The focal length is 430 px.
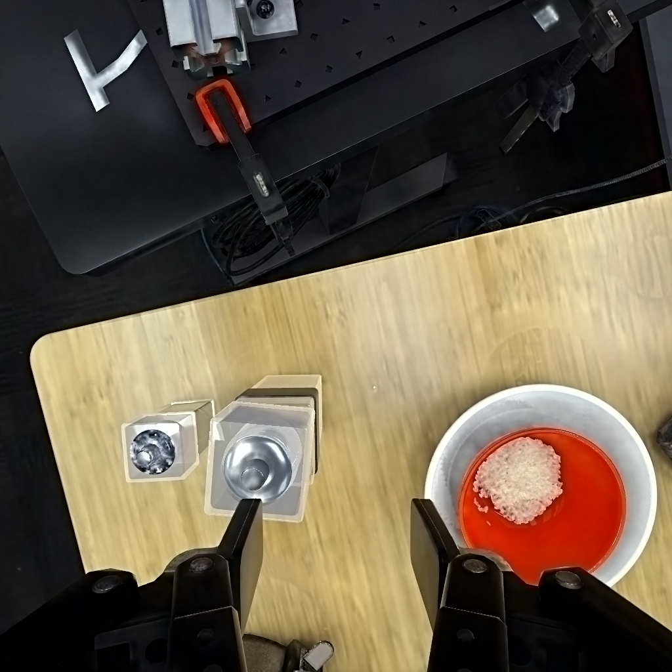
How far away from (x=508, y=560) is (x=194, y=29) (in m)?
0.417

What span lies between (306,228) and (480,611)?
1027mm

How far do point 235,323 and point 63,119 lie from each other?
0.204 metres

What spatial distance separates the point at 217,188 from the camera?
33.7cm

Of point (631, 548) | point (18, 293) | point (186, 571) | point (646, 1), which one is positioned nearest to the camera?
point (186, 571)

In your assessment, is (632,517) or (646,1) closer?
(632,517)

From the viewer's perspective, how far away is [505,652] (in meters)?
0.070

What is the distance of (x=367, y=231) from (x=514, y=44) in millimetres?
785

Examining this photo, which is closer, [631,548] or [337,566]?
[631,548]

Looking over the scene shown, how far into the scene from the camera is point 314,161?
0.337 m

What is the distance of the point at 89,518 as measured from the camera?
35.3 centimetres

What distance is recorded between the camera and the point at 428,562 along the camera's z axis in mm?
118

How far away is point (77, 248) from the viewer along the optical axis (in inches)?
13.34

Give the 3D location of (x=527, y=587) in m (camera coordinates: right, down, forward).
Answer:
(0.045, 0.059, 0.101)

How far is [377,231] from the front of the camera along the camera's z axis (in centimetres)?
111.6

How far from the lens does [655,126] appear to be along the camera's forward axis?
1.093 meters

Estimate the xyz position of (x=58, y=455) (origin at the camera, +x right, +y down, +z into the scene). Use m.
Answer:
(-0.223, 0.096, 0.350)
